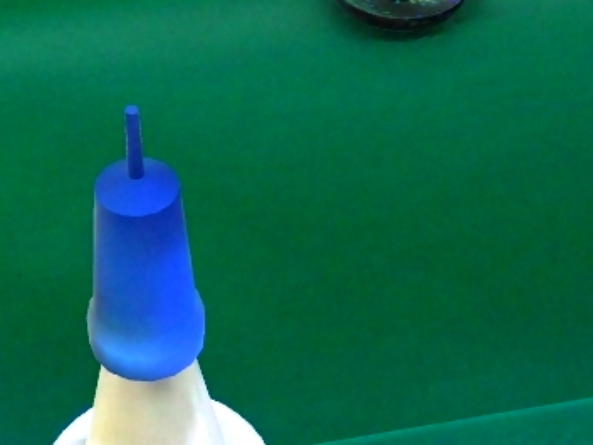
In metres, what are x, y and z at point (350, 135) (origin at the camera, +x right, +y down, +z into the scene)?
(0.015, -0.024, 0.347)

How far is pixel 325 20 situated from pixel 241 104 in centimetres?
4.7

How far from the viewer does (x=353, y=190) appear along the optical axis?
332mm

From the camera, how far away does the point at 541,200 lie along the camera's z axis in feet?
1.091

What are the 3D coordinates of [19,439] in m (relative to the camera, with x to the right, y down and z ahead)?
(-0.062, 0.048, 0.272)

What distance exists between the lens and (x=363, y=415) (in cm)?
28.1

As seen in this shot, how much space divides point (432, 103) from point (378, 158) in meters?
0.029

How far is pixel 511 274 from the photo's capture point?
314 mm

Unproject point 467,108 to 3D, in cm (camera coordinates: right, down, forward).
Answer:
(4.9, -3.2, 35.8)

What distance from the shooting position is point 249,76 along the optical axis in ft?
1.193

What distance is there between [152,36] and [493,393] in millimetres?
157

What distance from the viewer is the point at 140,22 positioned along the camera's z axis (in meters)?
0.380

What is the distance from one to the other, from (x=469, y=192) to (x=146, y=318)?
10.30 inches

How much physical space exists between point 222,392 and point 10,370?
0.050m

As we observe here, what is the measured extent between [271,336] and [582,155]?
108mm

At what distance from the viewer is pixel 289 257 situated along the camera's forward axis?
31.4 centimetres

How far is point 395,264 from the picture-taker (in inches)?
12.37

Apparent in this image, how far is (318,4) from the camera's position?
390mm
